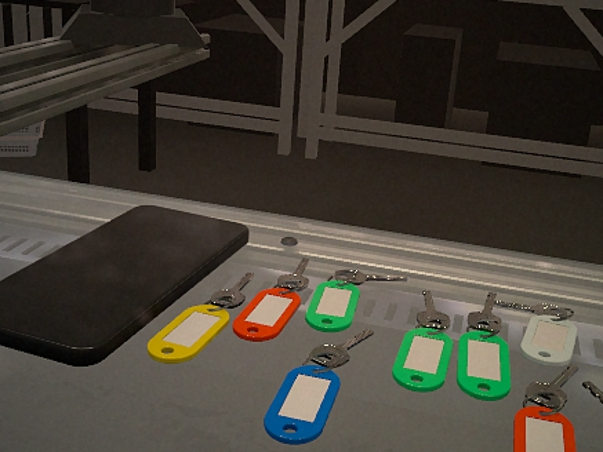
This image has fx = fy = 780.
Question: Which lies at the greater depth: the black rectangular slab near (138, 248) or the key near (483, 356)?
Answer: the black rectangular slab

Question: What's the as-the-crow-flies distance from point (134, 330) to the black rectangular slab near (138, 248)? Say it as you would aloud.
Answer: seven centimetres

Question: I need the actual distance from the key near (483, 356) to point (167, 262), not the on-screen one. Say it as you would aloud.
Answer: sixteen centimetres

Question: Work out how far point (331, 350) is from the camera's viewpoint. Say it as you would aloud.
Answer: thirty-three centimetres

Question: farther from camera: point (214, 222) or point (301, 403)?
Answer: point (214, 222)

Question: Can you tell if point (134, 330) is closer to the camera than point (167, 262)?
Answer: yes

Question: How much distance separates the camera from point (262, 334)? Say it as you would aloud.
Answer: thirty-four centimetres

